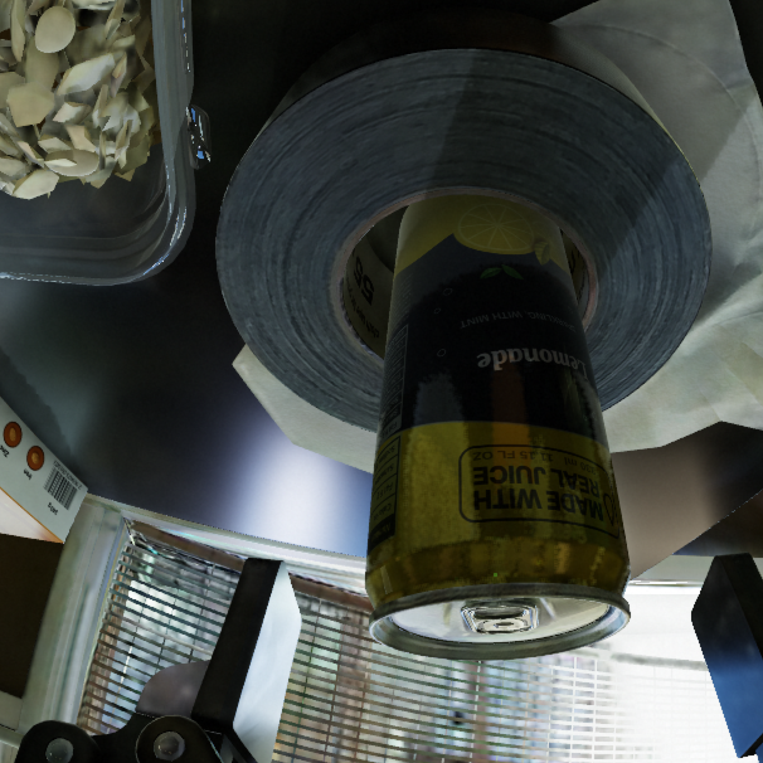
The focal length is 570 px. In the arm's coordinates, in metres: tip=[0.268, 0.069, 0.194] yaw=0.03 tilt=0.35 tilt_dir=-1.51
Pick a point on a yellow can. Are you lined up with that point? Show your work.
Yellow can: at (471, 356)
Going straight down, the gripper lands at: (481, 231)
Gap right in the picture ≈ -0.006 m
Gap up in the picture ≈ 0.024 m (measured parallel to the ground, though from here the point appears below the landing spot)
Picture right, in the arm's axes = (cos(yaw), sin(yaw)) = (cos(0.03), sin(0.03)) = (1.000, 0.030)
Picture up, in the arm's axes = (-sin(yaw), cos(yaw)) = (-0.030, 1.000)
Move = gap right × picture right + gap up × picture up = -0.006 × (1.000, 0.030) + 0.024 × (-0.030, 1.000) = (-0.007, 0.024) m
Goal = tip + move = (0.268, 0.069) + (-0.007, 0.024) = (0.261, 0.093) m
Length of the move = √((-0.007)² + 0.024²) = 0.025 m
Lined up (within 0.02 m)? 0.025 ≥ 0.02, so no
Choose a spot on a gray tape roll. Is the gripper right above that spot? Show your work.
Gray tape roll: at (277, 226)
Going straight down, the gripper lands at: (481, 231)
Gap right in the picture ≈ -0.059 m
Gap up in the picture ≈ 0.030 m
Picture right, in the arm's axes = (cos(yaw), sin(yaw)) = (cos(0.03), sin(0.03)) = (1.000, 0.030)
Picture up, in the arm's axes = (-sin(yaw), cos(yaw)) = (-0.030, 1.000)
Move = gap right × picture right + gap up × picture up = -0.059 × (1.000, 0.030) + 0.030 × (-0.030, 1.000) = (-0.060, 0.028) m
Goal = tip + move = (0.268, 0.069) + (-0.060, 0.028) = (0.208, 0.097) m
Length of the move = √((-0.060)² + 0.028²) = 0.066 m
Lined up (within 0.02 m)? 0.066 ≥ 0.02, so no
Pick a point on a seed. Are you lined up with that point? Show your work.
Seed: at (56, 23)
Going straight down, the gripper lands at: (481, 231)
Gap right in the picture ≈ -0.104 m
Gap up in the picture ≈ 0.099 m
Picture right, in the arm's axes = (cos(yaw), sin(yaw)) = (cos(0.03), sin(0.03)) = (1.000, 0.030)
Picture up, in the arm's axes = (-sin(yaw), cos(yaw)) = (-0.030, 1.000)
Move = gap right × picture right + gap up × picture up = -0.104 × (1.000, 0.030) + 0.099 × (-0.030, 1.000) = (-0.107, 0.096) m
Goal = tip + move = (0.268, 0.069) + (-0.107, 0.096) = (0.161, 0.165) m
Length of the move = √((-0.107)² + 0.096²) = 0.144 m
Lined up (within 0.02 m)? 0.144 ≥ 0.02, so no
